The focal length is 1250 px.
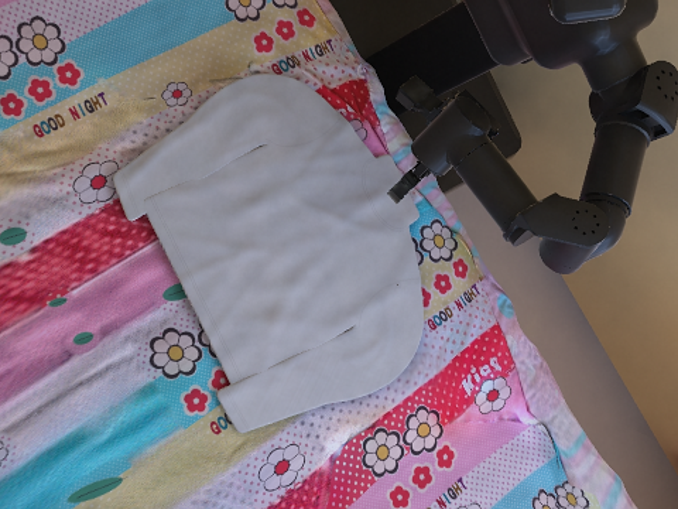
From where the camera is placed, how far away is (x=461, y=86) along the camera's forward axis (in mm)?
2969

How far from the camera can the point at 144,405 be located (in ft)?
6.94

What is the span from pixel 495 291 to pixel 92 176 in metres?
0.87

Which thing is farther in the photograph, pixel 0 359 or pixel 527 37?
pixel 527 37

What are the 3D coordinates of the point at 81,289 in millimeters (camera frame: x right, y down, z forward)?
(-436, 59, 2106)

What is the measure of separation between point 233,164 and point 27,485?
2.207ft

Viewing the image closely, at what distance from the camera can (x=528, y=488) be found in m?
2.48

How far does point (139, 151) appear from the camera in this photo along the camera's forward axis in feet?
7.23

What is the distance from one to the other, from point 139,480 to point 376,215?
685mm

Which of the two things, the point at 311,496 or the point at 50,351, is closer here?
the point at 50,351

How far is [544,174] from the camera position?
10.512 feet

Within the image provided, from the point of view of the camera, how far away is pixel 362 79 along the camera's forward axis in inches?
96.55

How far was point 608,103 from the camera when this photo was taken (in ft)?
6.92

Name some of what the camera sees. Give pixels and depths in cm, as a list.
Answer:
- white cloth [264, 311]: 224.4 cm

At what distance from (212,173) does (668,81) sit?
798mm

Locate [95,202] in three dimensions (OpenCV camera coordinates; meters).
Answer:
(-0.418, -0.088, 2.137)

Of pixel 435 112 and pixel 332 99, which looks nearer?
pixel 435 112

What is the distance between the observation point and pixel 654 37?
273.0 centimetres
